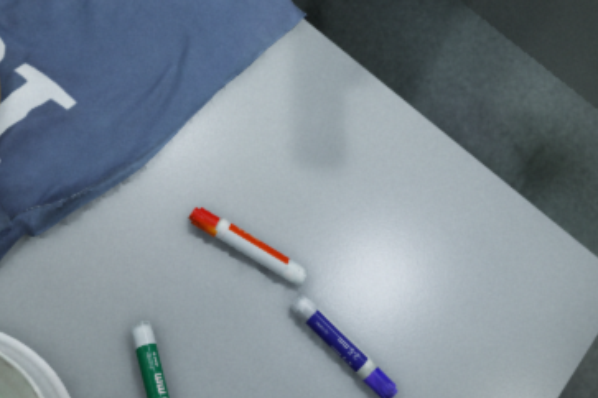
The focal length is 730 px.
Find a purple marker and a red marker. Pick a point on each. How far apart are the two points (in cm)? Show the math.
Purple marker: at (320, 324), depth ≈ 65.3 cm
Red marker: at (292, 270), depth ≈ 66.4 cm
Gap in the image plane ≈ 5.4 cm
Depth gap = 66.4 - 65.3 = 1.1 cm
Distance = √(gap in the image plane² + depth gap²) = √(5.4² + 1.1²) = 5.5 cm
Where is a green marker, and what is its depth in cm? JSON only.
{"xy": [162, 397], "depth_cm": 60.9}
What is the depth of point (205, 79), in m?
0.725
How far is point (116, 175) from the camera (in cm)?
66.9
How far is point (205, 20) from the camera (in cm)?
74.6
